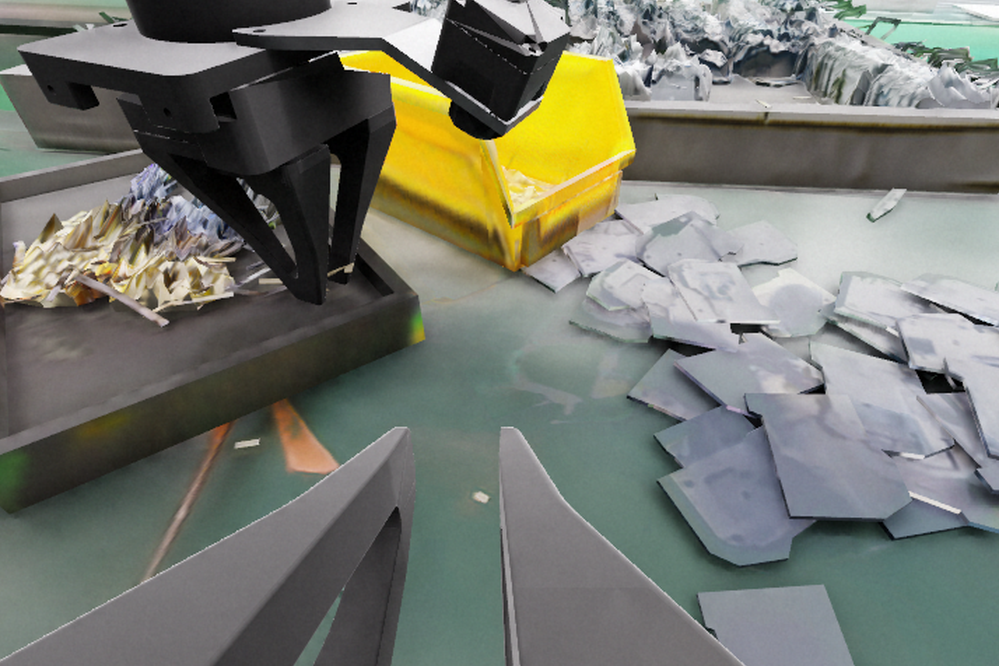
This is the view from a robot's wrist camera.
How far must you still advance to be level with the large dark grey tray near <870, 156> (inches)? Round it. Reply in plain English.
The forward distance from the fingertips along the approach axis to the large dark grey tray near <870, 156> is 11 inches.

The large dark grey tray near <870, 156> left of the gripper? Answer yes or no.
No

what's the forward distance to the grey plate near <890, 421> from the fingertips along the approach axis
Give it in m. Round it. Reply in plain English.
The axial distance from the jaws to the grey plate near <890, 421> is 0.07 metres.

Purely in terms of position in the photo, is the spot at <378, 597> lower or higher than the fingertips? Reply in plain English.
The spot at <378, 597> is lower in the photo.

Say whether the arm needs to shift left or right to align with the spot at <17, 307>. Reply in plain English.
With respect to the fingers, the spot at <17, 307> is located on the left.

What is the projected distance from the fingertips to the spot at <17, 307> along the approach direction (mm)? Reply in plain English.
The gripper's remaining advance to be level with the spot at <17, 307> is 133 millimetres.

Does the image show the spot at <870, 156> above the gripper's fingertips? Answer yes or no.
Yes.

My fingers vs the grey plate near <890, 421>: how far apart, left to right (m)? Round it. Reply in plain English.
Lining my fingers up with the grey plate near <890, 421> takes a sideways move of 0.15 metres right.

